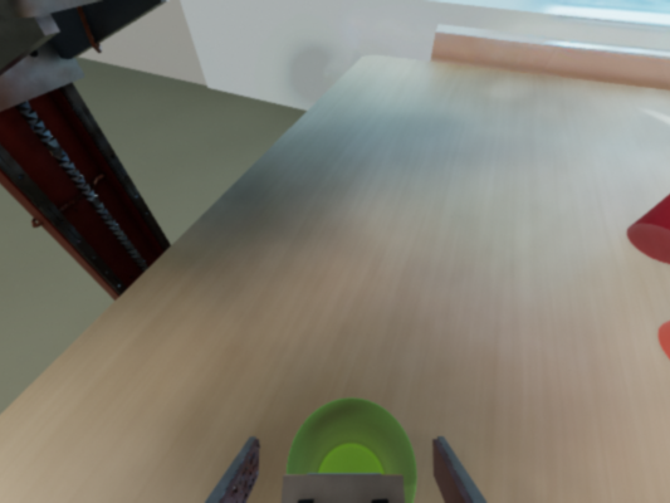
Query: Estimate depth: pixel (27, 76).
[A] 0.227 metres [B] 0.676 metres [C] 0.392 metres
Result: [C]
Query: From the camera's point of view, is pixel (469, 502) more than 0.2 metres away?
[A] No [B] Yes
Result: [A]
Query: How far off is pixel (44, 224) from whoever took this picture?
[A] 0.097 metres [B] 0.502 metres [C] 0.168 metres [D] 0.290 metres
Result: [B]
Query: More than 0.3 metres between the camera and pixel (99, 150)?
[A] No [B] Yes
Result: [B]
